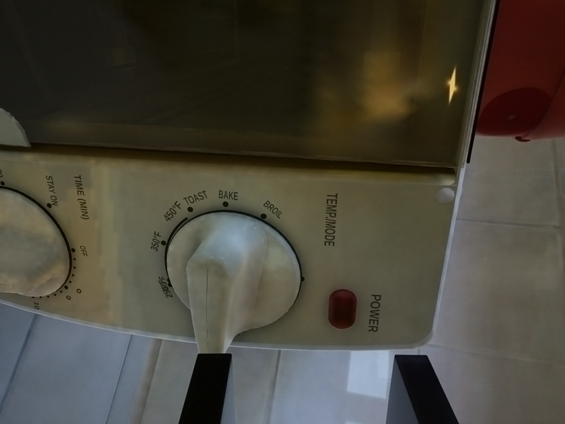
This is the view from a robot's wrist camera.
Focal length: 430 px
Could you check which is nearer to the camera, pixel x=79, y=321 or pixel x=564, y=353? pixel x=79, y=321
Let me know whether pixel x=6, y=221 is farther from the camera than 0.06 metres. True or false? true
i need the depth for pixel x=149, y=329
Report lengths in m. 0.145 metres
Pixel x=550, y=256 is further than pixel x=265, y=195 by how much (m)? 0.239 metres
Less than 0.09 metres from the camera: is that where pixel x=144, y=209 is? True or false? false
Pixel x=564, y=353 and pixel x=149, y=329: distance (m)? 0.323 metres
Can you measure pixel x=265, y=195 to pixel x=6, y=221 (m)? 0.084 metres
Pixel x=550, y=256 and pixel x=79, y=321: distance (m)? 0.358 metres
